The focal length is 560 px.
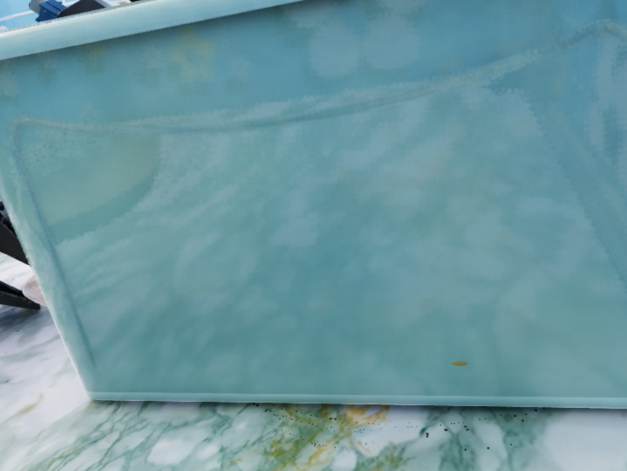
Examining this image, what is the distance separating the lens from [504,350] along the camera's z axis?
239 millimetres

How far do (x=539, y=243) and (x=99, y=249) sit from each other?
19.7cm

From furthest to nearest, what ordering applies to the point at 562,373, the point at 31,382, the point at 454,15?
the point at 31,382, the point at 562,373, the point at 454,15

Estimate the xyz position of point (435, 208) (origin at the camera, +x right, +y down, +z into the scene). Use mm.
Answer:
(48, -11, 219)

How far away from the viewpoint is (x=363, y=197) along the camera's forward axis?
8.80 inches

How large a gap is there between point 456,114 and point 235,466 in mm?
175

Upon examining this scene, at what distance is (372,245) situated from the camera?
0.761 feet

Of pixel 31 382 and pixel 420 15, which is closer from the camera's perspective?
pixel 420 15

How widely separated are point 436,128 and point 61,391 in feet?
0.881

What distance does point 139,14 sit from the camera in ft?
0.644

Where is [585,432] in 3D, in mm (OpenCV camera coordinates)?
(113, 82, 231)

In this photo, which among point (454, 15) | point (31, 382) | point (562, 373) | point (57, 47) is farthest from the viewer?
point (31, 382)

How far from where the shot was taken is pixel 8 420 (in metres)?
0.310

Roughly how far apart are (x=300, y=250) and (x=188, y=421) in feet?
0.372

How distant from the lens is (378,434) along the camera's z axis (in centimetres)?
25.1

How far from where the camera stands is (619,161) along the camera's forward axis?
197 mm

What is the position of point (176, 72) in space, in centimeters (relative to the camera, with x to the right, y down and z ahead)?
(-5.4, -6.4, 21.7)

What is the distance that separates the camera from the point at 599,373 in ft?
0.766

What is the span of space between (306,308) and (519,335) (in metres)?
0.093

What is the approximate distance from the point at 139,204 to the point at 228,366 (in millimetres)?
92

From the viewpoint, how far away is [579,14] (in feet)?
0.590

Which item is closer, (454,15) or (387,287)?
(454,15)
